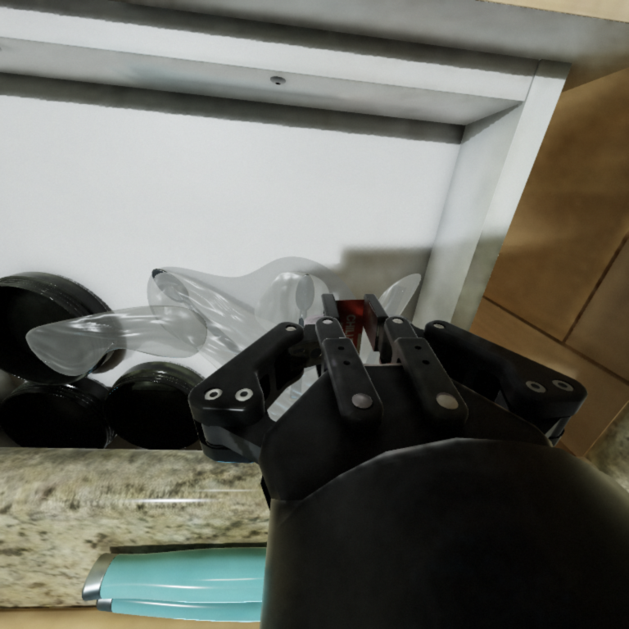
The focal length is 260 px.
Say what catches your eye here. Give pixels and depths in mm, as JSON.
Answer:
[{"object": "teal utensil", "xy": [232, 589], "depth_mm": 144}]

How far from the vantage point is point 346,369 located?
8.7cm

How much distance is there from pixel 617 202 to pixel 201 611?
411mm

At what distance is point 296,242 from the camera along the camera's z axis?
8.09 inches

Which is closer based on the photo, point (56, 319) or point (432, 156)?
point (432, 156)

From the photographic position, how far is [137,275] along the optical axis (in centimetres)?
21.1

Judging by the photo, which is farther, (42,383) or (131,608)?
(42,383)

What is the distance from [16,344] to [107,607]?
0.22 metres

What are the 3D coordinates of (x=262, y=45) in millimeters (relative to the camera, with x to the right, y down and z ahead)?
(-23, -121, 117)

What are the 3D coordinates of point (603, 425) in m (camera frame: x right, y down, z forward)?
(0.231, 0.089, 0.207)

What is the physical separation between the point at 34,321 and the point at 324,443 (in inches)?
11.27

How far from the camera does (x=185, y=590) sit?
0.467 feet

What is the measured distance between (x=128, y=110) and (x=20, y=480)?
22.9 cm

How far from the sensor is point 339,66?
12.1 centimetres

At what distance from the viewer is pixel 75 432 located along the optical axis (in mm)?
278

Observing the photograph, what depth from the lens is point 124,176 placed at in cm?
18.1

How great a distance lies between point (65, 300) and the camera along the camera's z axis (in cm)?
19.4

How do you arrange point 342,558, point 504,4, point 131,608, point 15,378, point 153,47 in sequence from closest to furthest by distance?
1. point 342,558
2. point 504,4
3. point 153,47
4. point 131,608
5. point 15,378
